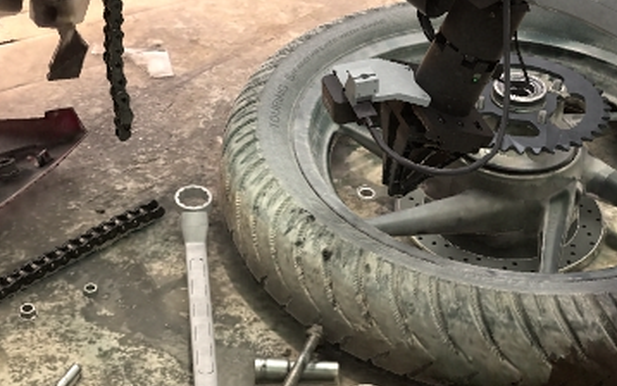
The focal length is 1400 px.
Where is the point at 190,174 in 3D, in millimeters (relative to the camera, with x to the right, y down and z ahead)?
(-136, -21, 1607)

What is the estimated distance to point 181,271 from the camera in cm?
146.9

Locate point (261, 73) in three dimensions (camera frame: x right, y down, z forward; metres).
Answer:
(-0.053, -0.133, 1.560)

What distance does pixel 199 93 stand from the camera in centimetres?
174.4

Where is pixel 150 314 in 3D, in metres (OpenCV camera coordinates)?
(-0.160, 0.123, 1.413)

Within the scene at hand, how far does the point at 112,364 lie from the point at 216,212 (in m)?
0.261

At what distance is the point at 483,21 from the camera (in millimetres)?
1120

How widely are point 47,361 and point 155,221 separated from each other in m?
0.241

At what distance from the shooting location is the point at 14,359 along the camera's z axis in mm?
1353

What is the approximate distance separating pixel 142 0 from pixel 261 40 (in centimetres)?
19.1

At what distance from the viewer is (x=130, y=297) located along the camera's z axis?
143.3 centimetres

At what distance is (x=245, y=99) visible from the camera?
1523mm

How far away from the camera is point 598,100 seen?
147.3 cm

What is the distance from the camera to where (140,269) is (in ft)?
4.819

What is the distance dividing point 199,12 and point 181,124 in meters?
0.272

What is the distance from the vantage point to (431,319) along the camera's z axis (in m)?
1.271

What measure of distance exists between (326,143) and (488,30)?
441 millimetres
